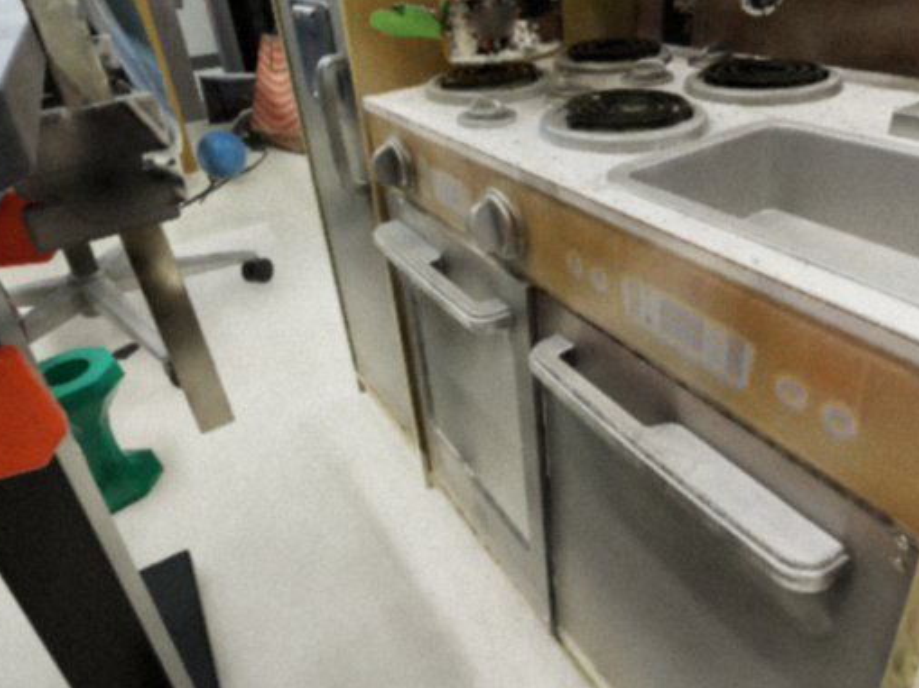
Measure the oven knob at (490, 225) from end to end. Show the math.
Actual size ≈ 4.4 cm
Edge pixels: (490, 195), (490, 252)
Size in the image = 252 − 195 = 57 px
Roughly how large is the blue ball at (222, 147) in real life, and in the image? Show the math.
Actual size ≈ 15.7 cm
Edge pixels: (222, 130), (222, 178)
Size in the image = 178 − 130 = 48 px
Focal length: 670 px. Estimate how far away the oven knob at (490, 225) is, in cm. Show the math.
Distance = focal length × actual size / size in the image = 670 × 4.4 / 57 = 51.7 cm
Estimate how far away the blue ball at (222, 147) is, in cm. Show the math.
Distance = focal length × actual size / size in the image = 670 × 15.7 / 48 = 219.1 cm
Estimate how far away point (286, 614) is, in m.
0.81
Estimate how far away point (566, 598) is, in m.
0.68
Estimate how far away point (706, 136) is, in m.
0.50
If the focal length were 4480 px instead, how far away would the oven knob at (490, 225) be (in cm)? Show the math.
Distance = focal length × actual size / size in the image = 4480 × 4.4 / 57 = 345.8 cm
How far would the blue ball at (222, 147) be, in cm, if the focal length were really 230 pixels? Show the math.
Distance = focal length × actual size / size in the image = 230 × 15.7 / 48 = 75.2 cm
